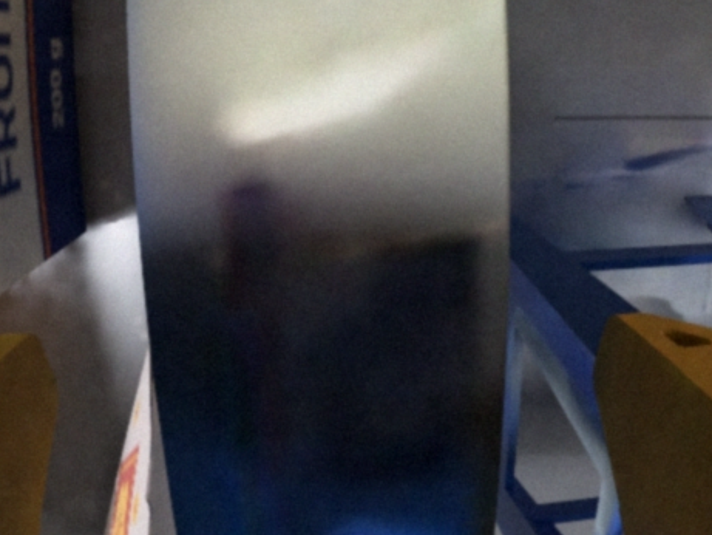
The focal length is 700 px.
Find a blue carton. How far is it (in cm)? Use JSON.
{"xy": [315, 376], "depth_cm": 9.2}
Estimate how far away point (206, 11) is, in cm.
8.1
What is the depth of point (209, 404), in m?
0.093
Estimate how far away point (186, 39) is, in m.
0.082
